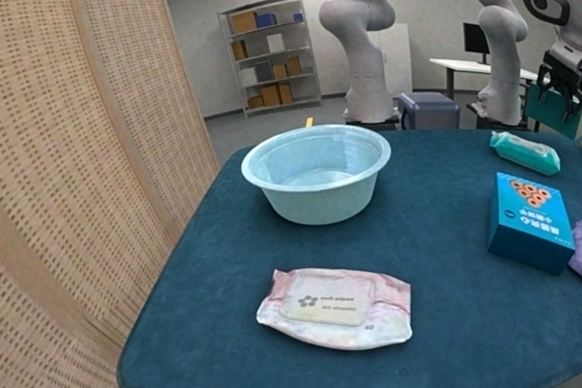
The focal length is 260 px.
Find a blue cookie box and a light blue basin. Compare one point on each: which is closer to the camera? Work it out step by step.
Blue cookie box: at (538, 231), depth ~ 22.9 cm
Light blue basin: at (327, 156), depth ~ 54.2 cm
Compare the depths: 22.9 < 54.2
Answer: blue cookie box
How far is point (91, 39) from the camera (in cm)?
50.7
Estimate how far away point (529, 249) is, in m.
0.240
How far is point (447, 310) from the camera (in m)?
0.254
